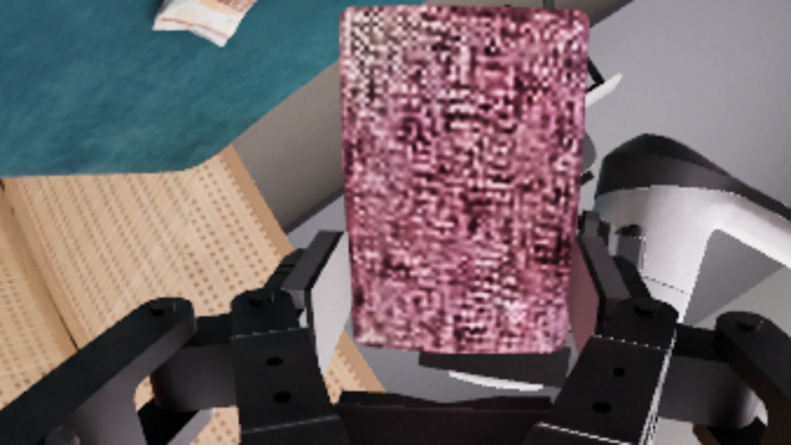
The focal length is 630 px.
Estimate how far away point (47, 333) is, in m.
0.88
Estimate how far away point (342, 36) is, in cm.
13.8
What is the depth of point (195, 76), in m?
0.66
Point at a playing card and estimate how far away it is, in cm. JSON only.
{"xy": [504, 151], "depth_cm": 14.4}
